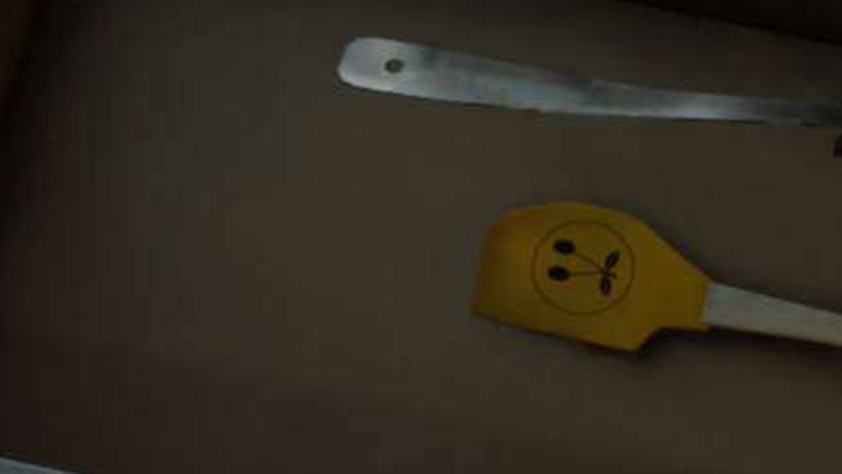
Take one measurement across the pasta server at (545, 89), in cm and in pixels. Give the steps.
Physical span ≈ 19.2 cm
Endpoints: (341, 60), (801, 126)
Span in pixels = √((801 − 341)² + (126 − 60)²) = 465 px
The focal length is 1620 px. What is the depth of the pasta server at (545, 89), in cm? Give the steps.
Depth = focal length × physical span ÷ span in pixels = 1620 × 19.2 ÷ 465 = 66.9 cm
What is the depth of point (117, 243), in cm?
76.3
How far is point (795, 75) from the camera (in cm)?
78.6
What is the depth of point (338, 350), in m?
0.751
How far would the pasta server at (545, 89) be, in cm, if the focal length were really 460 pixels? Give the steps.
Depth = focal length × physical span ÷ span in pixels = 460 × 19.2 ÷ 465 = 19.0 cm
